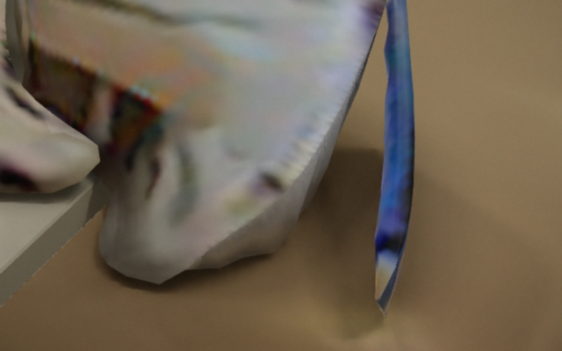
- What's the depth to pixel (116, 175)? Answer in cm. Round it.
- 59 centimeters
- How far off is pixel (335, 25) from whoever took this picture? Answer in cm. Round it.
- 58 centimeters
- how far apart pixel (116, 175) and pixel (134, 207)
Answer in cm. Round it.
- 2 centimeters
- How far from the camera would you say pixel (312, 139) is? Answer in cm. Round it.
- 55 centimeters
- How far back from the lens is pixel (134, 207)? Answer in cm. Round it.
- 57 centimeters
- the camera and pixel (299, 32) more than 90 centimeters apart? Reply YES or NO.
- NO
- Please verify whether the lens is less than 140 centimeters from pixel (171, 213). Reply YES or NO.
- YES
